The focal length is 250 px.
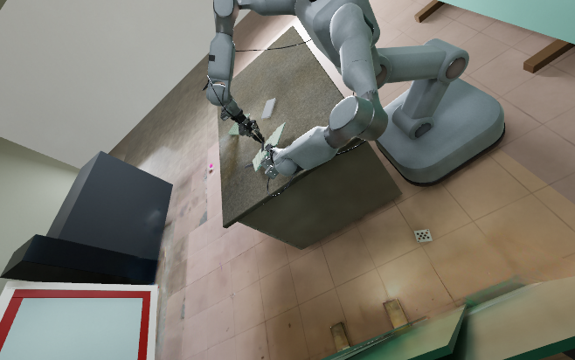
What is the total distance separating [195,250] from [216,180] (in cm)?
81.0

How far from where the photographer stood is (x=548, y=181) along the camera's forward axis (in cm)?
116.8

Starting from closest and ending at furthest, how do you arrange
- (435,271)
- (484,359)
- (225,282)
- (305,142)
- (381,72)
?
(484,359), (305,142), (381,72), (435,271), (225,282)

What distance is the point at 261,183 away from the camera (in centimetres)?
129.6

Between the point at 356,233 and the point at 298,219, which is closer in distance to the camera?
the point at 298,219

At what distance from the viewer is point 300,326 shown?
5.284ft

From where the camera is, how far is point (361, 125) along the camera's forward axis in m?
0.574

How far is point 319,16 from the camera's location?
0.787 meters

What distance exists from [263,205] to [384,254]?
0.791m

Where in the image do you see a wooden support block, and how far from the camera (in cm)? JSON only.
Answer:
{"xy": [394, 307], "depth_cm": 132.0}

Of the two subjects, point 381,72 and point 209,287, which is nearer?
point 381,72

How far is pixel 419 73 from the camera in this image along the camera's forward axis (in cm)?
109.5

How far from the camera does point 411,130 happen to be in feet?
4.377

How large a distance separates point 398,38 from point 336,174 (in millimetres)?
1798

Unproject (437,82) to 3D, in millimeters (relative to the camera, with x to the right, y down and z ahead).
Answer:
(729, -473, 1167)

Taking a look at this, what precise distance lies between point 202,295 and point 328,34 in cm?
226.6

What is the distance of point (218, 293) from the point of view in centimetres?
216.7

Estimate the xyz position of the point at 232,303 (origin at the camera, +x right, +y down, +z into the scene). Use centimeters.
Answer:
(-43.1, 97.3, 202.5)
